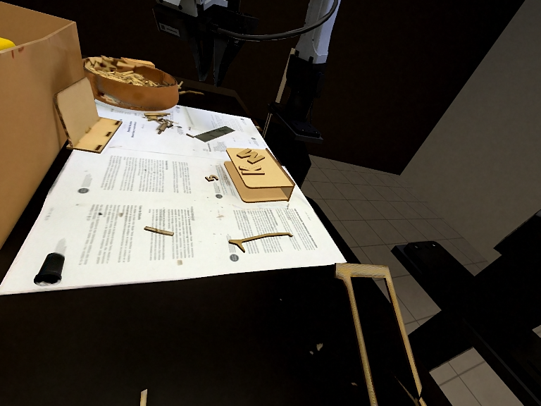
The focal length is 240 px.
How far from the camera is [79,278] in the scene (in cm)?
18.0

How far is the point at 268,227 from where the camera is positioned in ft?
0.95

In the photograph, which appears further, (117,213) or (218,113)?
(218,113)

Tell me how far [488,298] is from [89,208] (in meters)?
0.41

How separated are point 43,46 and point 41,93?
0.04 meters

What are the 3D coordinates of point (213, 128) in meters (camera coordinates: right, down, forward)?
(-0.109, -0.143, 0.466)

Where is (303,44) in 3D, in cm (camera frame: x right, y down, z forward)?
(7.1, -34.2, 52.3)

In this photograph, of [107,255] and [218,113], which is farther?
[218,113]

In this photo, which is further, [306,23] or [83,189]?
[306,23]

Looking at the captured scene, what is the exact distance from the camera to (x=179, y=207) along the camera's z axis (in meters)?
0.27

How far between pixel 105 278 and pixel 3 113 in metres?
0.14

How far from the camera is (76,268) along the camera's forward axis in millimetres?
185

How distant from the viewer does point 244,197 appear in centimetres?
31.6

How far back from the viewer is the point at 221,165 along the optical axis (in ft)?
1.20

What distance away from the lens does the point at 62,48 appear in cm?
28.4

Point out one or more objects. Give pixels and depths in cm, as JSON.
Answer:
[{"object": "small black cap", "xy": [51, 271], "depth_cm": 16.6}, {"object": "white printed paper sheets", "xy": [108, 252], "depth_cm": 20.3}, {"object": "forked wooden stick", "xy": [239, 242], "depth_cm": 25.3}, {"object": "printed papers", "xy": [129, 137], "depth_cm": 35.3}, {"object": "light wooden stand", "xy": [73, 114], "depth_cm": 29.3}, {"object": "round brown bowl", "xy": [158, 97], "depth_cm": 42.5}]

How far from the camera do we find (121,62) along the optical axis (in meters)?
0.48

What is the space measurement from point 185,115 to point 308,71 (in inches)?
11.22
